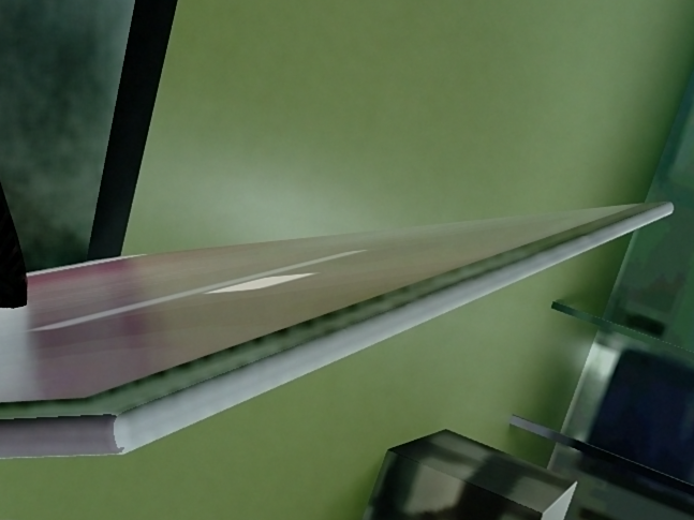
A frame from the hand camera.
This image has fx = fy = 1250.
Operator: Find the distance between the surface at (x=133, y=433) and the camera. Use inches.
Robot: Around 5.1 inches.
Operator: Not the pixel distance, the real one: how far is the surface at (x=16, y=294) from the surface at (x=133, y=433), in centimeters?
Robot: I get 6.9 centimeters.
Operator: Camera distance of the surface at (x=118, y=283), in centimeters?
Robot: It's 34.7 centimeters away.
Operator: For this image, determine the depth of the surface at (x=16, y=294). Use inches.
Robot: Its depth is about 7.6 inches.
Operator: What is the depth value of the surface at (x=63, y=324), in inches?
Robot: I'd estimate 9.3 inches.
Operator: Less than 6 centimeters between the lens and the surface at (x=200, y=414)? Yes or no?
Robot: No
